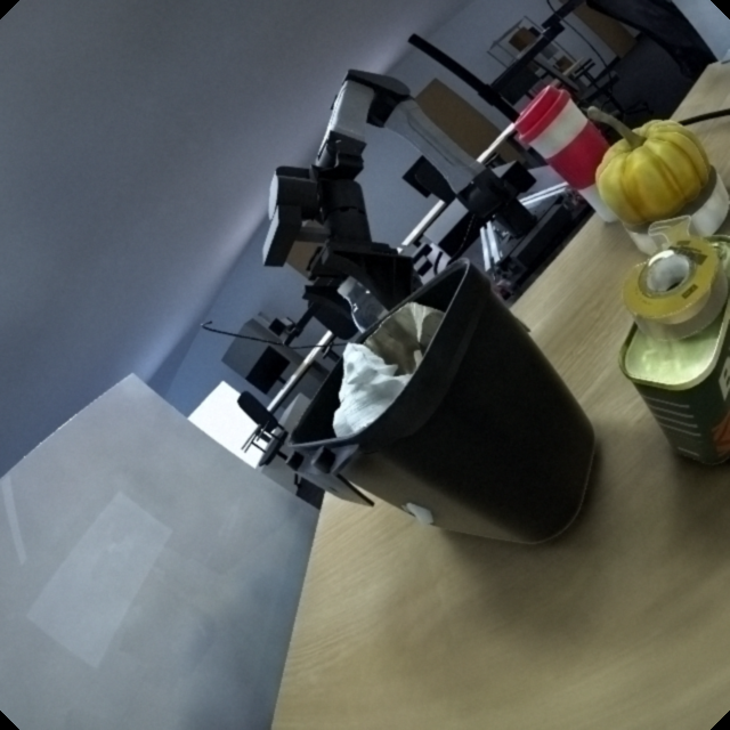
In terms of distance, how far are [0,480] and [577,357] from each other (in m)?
0.67

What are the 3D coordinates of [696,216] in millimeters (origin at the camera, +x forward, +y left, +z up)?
(181, -288, 129)

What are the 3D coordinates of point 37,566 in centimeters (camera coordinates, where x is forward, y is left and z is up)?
(21.4, 36.9, -22.6)

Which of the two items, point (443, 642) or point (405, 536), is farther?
point (405, 536)

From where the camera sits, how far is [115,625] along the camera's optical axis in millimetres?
238

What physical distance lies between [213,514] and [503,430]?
1.554 feet

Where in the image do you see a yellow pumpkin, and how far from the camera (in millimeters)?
(679, 169), 169 millimeters

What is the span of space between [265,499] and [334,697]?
0.38m

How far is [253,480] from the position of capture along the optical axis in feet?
1.89

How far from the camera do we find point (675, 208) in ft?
0.64

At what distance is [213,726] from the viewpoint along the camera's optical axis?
209 mm

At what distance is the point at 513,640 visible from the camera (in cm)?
15.5

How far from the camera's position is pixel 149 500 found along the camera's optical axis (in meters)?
0.40

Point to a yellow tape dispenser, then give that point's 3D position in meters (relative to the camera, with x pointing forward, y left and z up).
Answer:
(695, 311), at (0.096, -0.138, 0.022)

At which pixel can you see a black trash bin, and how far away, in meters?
(516, 426), 0.160 meters

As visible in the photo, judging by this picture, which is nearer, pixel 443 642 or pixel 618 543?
pixel 618 543

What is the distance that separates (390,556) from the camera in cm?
32.8

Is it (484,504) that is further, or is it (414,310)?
(414,310)

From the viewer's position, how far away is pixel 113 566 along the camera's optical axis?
29.2 cm

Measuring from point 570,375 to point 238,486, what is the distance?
0.52 metres
